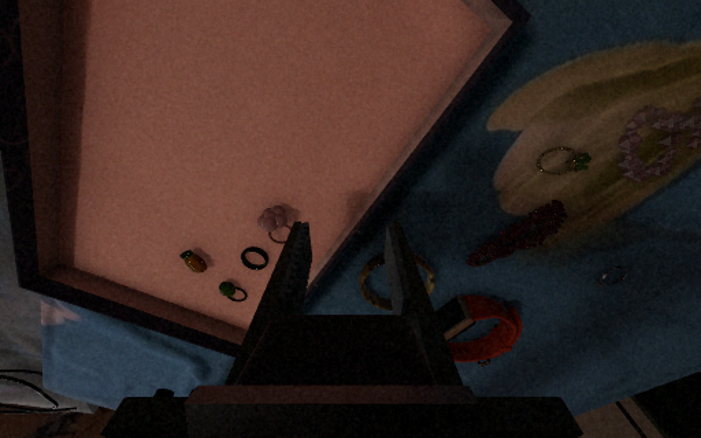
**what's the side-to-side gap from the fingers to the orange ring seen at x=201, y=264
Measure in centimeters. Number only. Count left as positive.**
11.6

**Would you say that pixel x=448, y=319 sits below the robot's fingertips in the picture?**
yes

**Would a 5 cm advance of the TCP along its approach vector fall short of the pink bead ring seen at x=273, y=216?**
no

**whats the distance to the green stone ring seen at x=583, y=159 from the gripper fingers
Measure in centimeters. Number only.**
15.2

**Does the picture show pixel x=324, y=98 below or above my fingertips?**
above

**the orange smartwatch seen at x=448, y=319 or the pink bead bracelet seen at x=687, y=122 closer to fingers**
orange smartwatch

